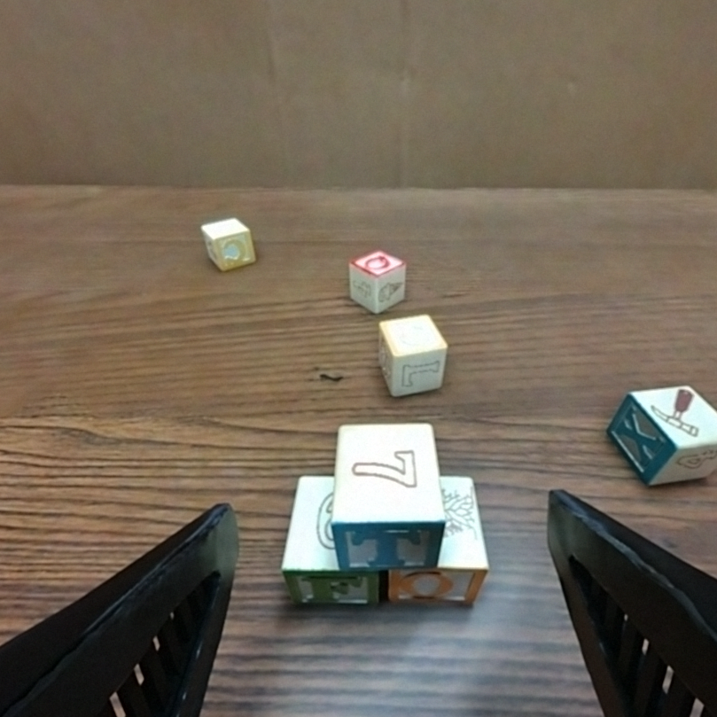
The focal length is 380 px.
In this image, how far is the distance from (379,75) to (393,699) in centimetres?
49.8

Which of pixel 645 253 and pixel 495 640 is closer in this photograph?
pixel 495 640

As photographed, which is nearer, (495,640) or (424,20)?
(495,640)

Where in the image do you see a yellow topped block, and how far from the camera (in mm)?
[419, 364], 195 mm

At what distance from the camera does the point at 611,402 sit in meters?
0.199

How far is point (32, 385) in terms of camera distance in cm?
22.5

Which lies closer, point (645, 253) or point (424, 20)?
point (645, 253)

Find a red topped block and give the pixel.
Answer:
(380, 269)

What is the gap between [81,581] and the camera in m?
0.151

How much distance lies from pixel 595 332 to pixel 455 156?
0.313 metres

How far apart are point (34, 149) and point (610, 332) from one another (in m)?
0.684

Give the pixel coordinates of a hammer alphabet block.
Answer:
(658, 423)

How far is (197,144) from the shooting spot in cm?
46.0

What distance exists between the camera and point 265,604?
142 mm

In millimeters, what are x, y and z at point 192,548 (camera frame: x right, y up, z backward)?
(-30, -35, -77)

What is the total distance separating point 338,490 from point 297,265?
0.816 ft

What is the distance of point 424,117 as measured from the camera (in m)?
0.416

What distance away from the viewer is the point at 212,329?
0.258 meters

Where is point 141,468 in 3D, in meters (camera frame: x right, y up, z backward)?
(-0.096, -0.048, -0.183)

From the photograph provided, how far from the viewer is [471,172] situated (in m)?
0.455
